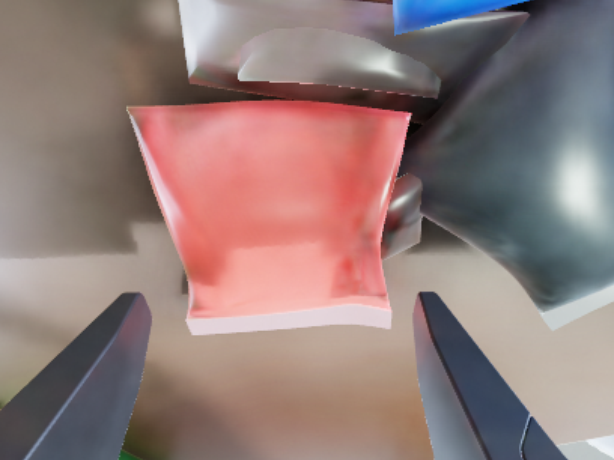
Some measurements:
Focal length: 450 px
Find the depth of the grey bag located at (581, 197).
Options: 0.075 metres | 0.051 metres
0.075 metres
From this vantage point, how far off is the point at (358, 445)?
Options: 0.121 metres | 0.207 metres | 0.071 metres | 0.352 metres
0.207 metres
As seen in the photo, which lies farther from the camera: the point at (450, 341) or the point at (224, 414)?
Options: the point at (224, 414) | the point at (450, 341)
the point at (224, 414)
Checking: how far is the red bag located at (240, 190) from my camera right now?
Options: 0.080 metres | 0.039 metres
0.080 metres
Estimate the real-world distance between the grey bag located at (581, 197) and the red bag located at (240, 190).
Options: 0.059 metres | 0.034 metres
0.059 metres
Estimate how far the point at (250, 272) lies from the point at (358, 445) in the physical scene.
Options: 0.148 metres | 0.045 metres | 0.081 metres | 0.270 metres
0.148 metres
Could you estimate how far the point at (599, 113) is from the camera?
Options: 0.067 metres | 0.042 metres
0.067 metres
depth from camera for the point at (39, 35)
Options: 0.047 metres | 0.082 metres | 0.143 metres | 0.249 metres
0.082 metres
